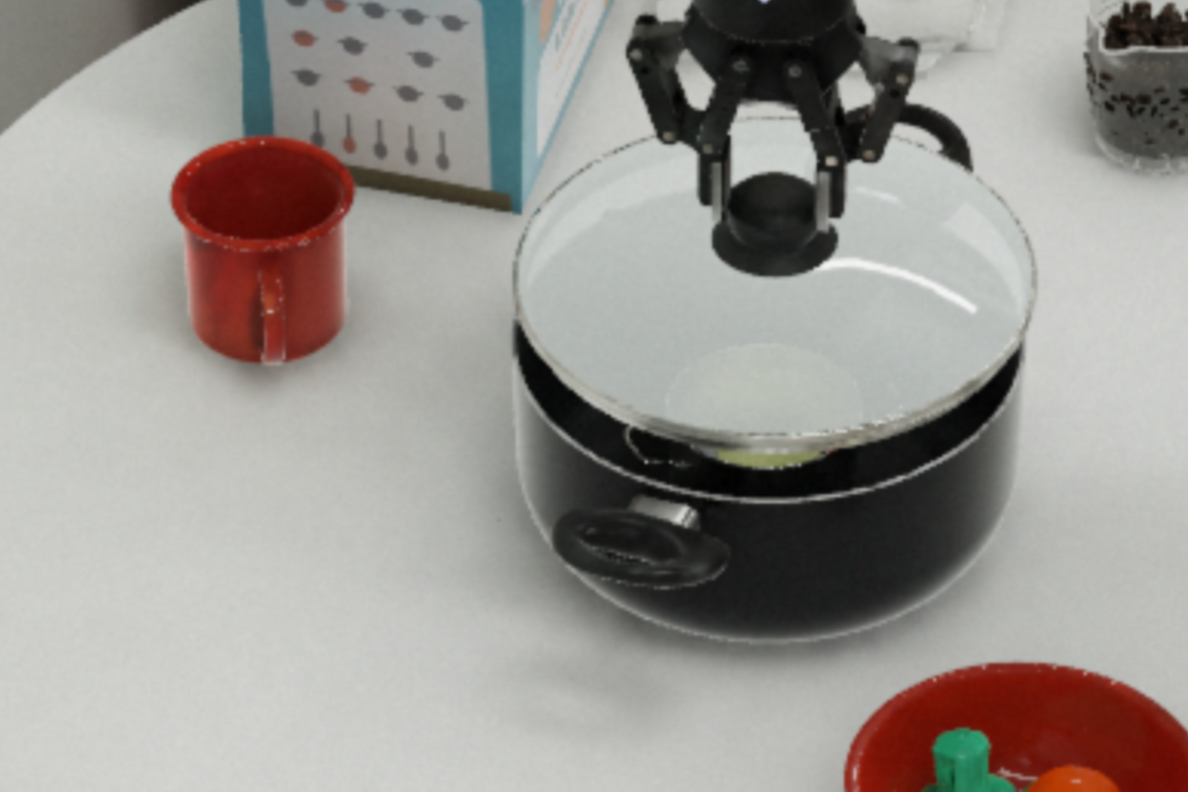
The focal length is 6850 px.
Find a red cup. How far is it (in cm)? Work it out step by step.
Pixel: (271, 299)
Opposite edges: (262, 135), (262, 365)
Span in the image = 365 - 135 = 230 px
Actual span ≈ 12.0 cm
Depth = focal length · actual span / span in the image = 6850 · 12.0 / 230 = 357.4 cm
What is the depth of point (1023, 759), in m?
3.130
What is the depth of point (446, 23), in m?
3.430
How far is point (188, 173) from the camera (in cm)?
339.9
